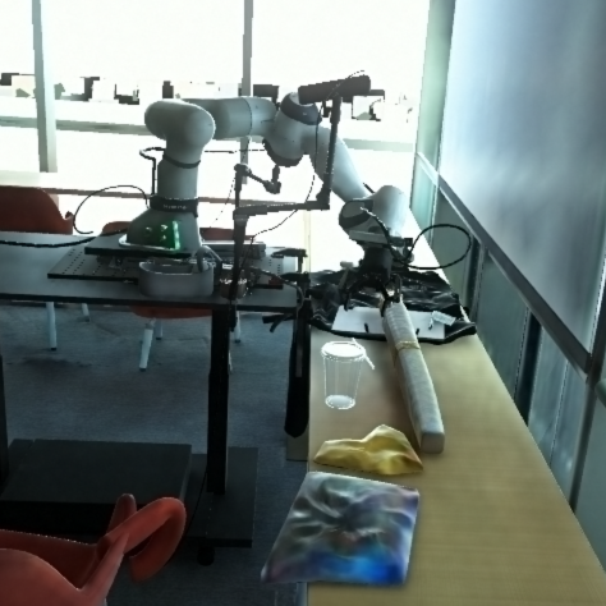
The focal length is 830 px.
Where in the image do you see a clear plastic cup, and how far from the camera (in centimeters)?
(341, 393), 174.0 centimeters

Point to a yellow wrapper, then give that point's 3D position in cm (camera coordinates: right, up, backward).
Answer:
(385,442), at (15.9, -27.1, -159.4)

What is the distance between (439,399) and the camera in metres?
1.826

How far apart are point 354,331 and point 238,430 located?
1.126m

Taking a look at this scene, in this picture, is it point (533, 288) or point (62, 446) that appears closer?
point (533, 288)

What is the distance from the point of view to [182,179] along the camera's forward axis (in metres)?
2.211

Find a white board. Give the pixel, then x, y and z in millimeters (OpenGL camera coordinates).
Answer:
(371, 317), at (188, -40, -2277)

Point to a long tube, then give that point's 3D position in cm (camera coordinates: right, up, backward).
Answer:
(395,336), at (22.8, -8.3, -203.1)

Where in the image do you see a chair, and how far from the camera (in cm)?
(62, 587), 122.0 cm

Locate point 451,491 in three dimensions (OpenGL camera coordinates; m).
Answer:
(0.264, -0.334, -1.454)

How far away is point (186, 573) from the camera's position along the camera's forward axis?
2.316 metres

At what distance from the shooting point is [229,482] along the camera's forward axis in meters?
2.597

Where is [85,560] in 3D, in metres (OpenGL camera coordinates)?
(-0.434, -0.514, -1.668)

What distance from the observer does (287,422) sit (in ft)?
8.665

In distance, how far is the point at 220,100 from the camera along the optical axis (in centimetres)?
225.3

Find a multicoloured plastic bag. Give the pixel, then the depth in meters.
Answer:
(371, 550), 1.252 meters

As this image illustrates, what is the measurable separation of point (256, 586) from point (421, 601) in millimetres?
1201

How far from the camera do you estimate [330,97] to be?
1.978 metres

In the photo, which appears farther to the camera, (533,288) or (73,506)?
(73,506)

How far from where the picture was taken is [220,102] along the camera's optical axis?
224.6cm

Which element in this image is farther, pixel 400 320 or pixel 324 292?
pixel 324 292

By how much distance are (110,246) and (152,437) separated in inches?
40.46

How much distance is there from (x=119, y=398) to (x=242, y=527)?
117.9 centimetres
